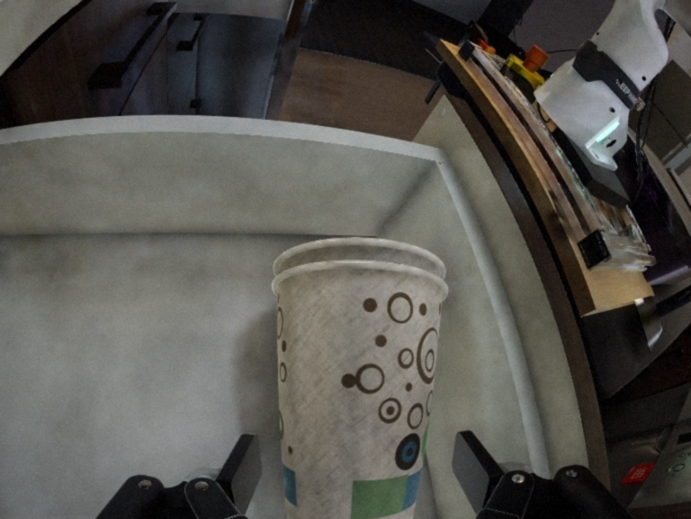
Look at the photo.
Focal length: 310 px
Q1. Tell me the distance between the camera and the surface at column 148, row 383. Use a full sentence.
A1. Relative to the camera, the surface at column 148, row 383 sits at a depth of 13.8 cm.

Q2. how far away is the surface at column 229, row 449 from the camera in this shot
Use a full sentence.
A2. From the viewpoint of this photo, the surface at column 229, row 449 is 13.8 cm away.

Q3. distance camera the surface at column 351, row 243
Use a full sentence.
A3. The camera depth at the surface at column 351, row 243 is 12.2 cm.

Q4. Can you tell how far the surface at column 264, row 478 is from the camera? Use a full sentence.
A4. In this image, the depth of the surface at column 264, row 478 is roughly 13.6 cm.

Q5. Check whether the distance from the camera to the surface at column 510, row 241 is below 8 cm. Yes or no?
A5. No

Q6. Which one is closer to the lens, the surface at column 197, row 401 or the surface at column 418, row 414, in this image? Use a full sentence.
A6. Weighing the surface at column 197, row 401 against the surface at column 418, row 414 for camera distance, the nearer is the surface at column 418, row 414.

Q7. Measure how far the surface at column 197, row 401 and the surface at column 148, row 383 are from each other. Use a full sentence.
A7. The actual distance between the surface at column 197, row 401 and the surface at column 148, row 383 is close to 2.9 cm.

